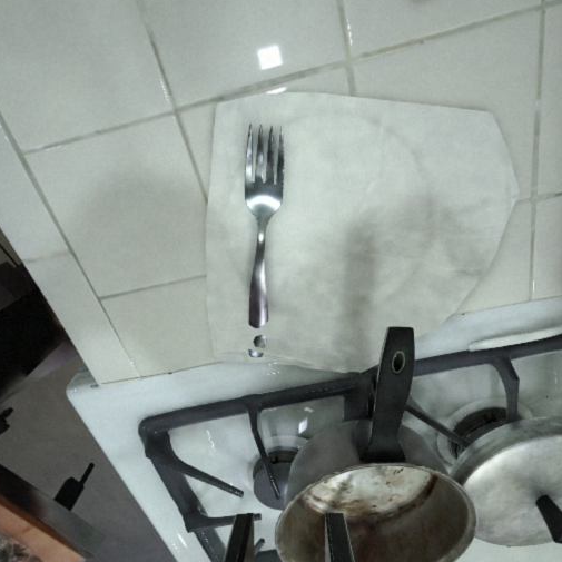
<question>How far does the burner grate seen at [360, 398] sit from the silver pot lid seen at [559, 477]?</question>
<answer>roughly 0.183 m</answer>
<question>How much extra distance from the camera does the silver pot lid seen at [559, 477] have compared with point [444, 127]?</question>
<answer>roughly 0.066 m</answer>
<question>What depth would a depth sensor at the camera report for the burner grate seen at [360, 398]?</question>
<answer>roughly 0.311 m</answer>
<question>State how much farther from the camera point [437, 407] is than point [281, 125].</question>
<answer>roughly 0.133 m</answer>
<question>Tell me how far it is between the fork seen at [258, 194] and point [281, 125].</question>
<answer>roughly 0.046 m</answer>
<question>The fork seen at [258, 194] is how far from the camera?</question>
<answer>roughly 0.249 m</answer>
